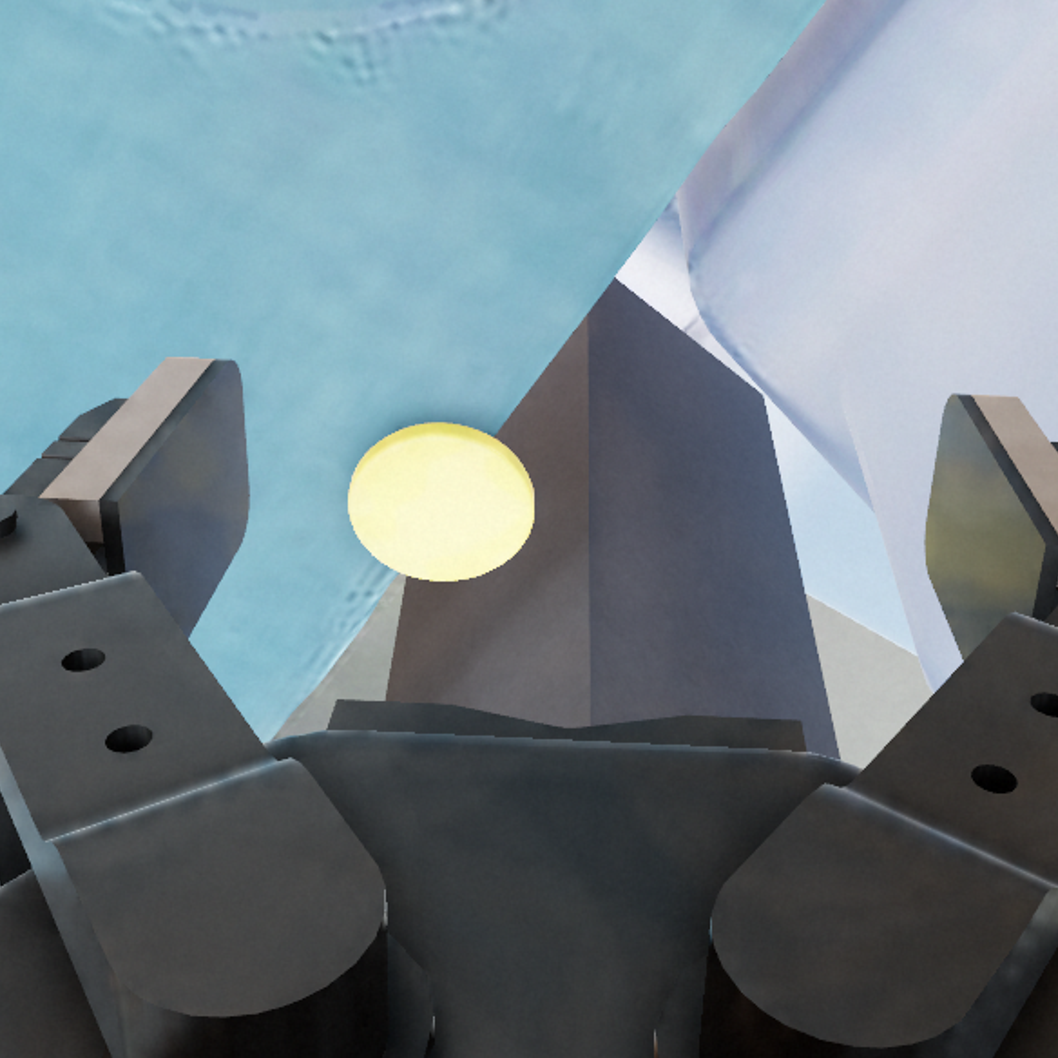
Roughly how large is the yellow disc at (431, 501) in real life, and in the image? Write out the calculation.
Physical span ≈ 4.9 cm
Edge pixels: (347, 501), (534, 501)
Span in pixels = 534 - 347 = 187 px
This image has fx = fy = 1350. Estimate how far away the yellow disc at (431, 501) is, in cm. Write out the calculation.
Distance from the camera = focal length * physical span / span in pixels = 1350 * 4.9 / 187 = 35.4 cm
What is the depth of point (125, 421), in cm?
12.7
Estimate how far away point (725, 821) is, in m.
0.079
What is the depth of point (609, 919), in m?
0.071
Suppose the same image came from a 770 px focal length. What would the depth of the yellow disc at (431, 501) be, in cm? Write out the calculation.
Distance from the camera = focal length * physical span / span in pixels = 770 * 4.9 / 187 = 20.2 cm
